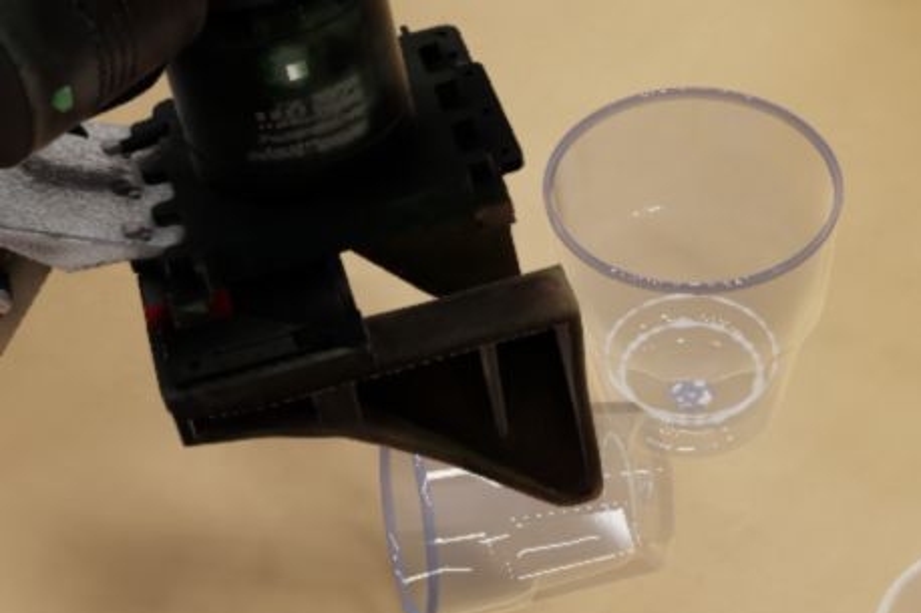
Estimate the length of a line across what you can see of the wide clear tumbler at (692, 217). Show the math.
Actual size ≈ 10.9 cm
Endpoints: (692, 86), (692, 460)
Apparent size = 460 − 86 = 374 px
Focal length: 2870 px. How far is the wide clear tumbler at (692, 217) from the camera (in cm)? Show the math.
Distance = focal length × actual size / apparent size = 2870 × 10.9 / 374 = 83.6 cm
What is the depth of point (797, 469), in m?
0.850
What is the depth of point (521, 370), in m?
0.726
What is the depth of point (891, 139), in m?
0.952
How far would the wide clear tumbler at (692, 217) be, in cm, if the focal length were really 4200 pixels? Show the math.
Distance = focal length × actual size / apparent size = 4200 × 10.9 / 374 = 122.4 cm
